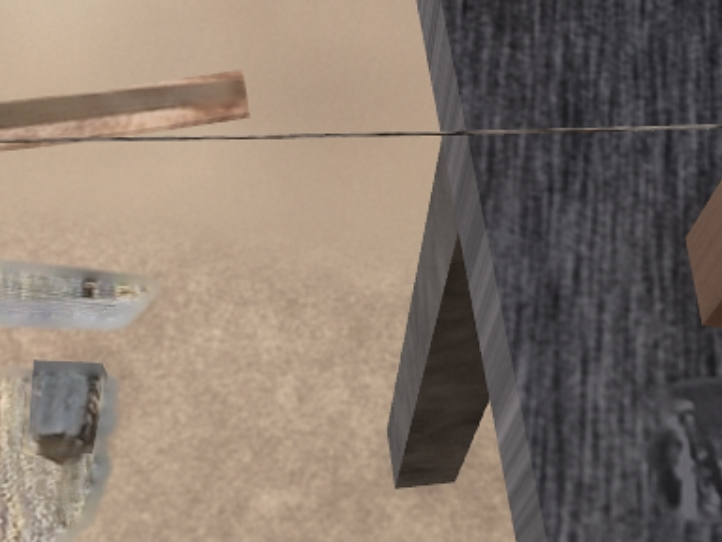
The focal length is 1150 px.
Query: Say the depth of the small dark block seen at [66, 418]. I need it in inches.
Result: Estimated at 51.1 in.
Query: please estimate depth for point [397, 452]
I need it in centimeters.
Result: Roughly 124.9 cm from the viewpoint.
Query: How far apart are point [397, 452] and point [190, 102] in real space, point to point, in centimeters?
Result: 92.5 cm
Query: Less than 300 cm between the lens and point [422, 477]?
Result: Yes.
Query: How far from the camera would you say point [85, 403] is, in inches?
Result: 51.4 in, roughly.
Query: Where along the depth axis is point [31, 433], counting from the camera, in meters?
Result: Depth: 1.288 m.
